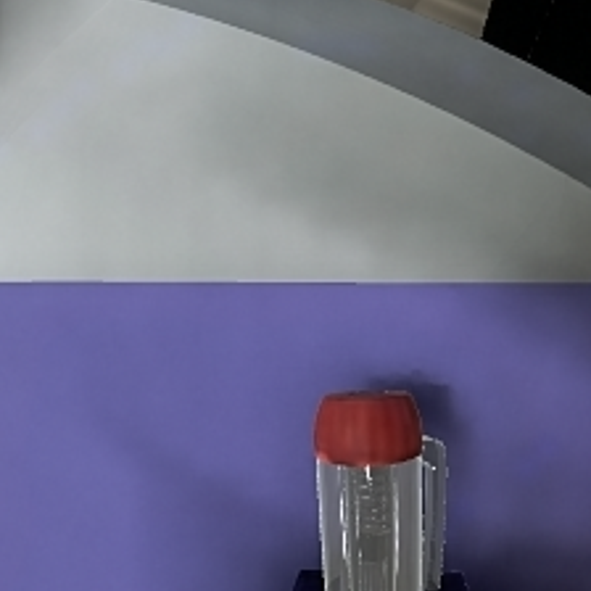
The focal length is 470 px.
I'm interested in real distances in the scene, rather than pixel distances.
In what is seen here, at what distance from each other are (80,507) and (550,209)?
0.114m

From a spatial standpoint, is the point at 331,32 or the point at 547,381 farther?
the point at 331,32

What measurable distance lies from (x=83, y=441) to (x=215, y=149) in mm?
67

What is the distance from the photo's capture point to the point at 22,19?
0.403ft

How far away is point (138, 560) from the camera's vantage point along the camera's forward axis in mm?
80

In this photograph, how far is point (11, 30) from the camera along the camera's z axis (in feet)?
0.402

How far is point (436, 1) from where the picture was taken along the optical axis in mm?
945

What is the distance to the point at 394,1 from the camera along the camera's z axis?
3.146 feet

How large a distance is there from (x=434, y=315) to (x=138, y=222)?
6.3cm

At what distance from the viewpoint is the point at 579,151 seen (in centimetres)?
8.7

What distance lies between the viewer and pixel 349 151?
9.3cm

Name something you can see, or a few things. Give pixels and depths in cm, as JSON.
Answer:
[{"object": "screwdriver", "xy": [360, 523], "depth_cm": 5.6}]

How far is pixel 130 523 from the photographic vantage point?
0.270 ft

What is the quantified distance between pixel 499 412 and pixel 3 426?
0.338 ft

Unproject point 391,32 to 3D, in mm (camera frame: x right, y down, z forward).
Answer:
(22, -65, 104)

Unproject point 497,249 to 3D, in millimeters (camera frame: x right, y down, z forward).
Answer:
(39, -9, 85)

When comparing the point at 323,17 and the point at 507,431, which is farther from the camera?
the point at 323,17
